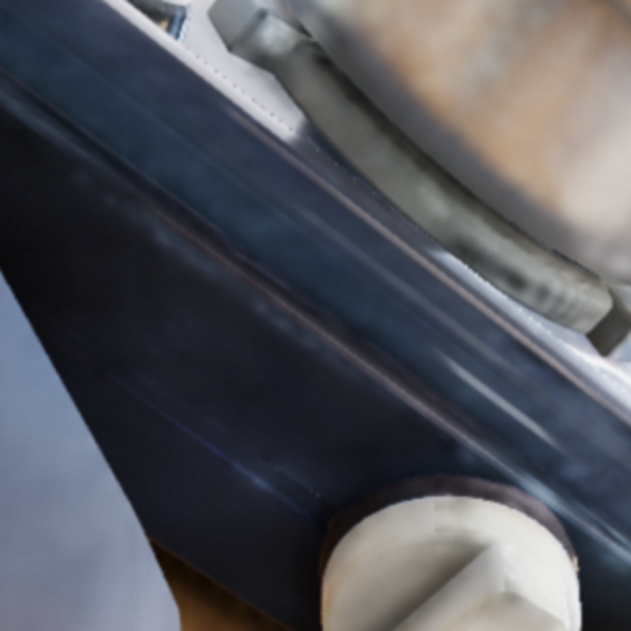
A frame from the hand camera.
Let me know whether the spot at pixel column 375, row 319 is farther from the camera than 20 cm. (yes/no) No.
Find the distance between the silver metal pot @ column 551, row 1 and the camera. Approx. 9.6 cm.
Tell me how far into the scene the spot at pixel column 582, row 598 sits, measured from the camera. Approx. 10.1 cm.
